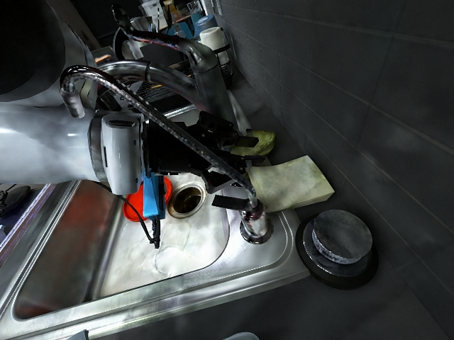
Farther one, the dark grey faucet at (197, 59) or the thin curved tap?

dark grey faucet

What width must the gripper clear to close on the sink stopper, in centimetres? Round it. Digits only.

7

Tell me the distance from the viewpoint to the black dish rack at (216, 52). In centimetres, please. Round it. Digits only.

48

